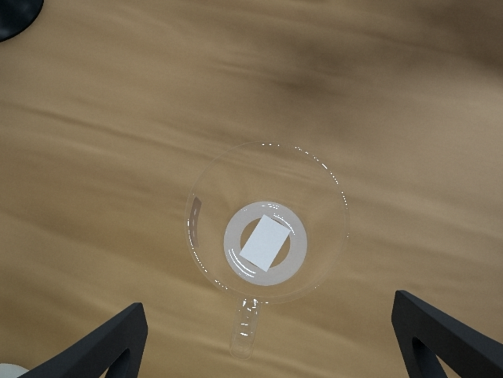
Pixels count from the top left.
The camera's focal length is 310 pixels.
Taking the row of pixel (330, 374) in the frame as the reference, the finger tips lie above it.
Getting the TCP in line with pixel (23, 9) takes 23.1 centimeters to the left and 12.6 centimeters up.
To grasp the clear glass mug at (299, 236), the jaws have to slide right.
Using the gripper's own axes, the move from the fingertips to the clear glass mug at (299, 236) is 2.8 centimeters to the right, 3.8 centimeters down and 11.2 centimeters forward.
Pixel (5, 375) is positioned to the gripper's left.
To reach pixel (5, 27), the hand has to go left.
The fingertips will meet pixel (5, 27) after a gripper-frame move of 24.5 centimeters to the left, 11.0 centimeters up and 23.9 centimeters forward.
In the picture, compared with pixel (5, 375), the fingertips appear higher.
